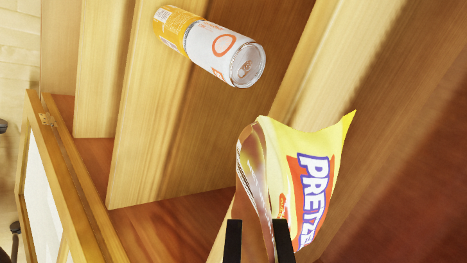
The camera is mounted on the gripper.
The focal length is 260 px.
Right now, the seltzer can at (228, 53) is 22.2 centimeters from the gripper tips.
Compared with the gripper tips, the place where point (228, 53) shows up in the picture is higher.
